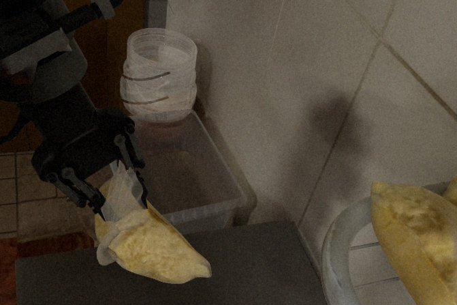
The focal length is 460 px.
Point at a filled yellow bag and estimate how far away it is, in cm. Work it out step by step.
Position in the image: (120, 241)
Edges: (109, 264), (165, 218)
Size in the image = sqrt((165 - 109)**2 + (264 - 218)**2) = 72 px
Physical size ~ 7.7 cm
Distance = focal length * physical size / size in the image = 460 * 7.7 / 72 = 49.2 cm
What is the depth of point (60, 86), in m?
0.34
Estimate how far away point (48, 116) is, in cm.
35.8
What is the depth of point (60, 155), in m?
0.39
